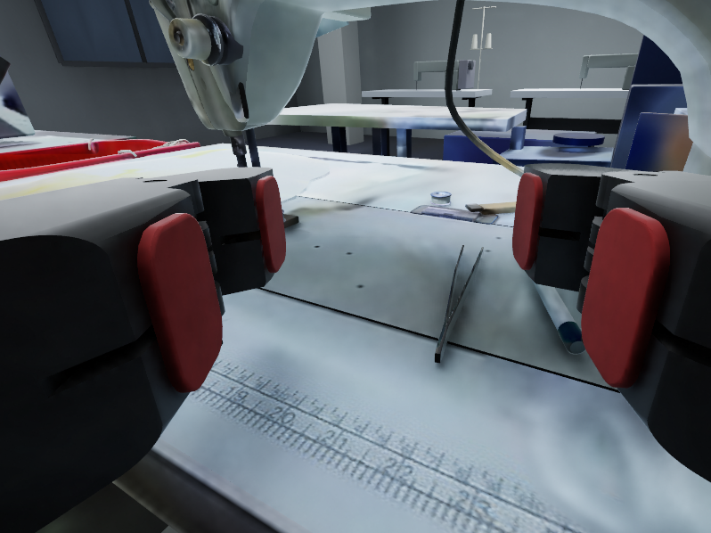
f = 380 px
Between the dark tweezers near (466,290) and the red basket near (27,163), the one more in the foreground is the dark tweezers.
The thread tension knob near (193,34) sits 9 inches from the camera.
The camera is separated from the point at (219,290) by 5 inches.
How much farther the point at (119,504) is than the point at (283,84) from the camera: 24 inches.
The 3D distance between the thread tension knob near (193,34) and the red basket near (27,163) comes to 32 inches.
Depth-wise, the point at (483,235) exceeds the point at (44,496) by 10 inches.
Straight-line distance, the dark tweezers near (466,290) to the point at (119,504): 43 inches.
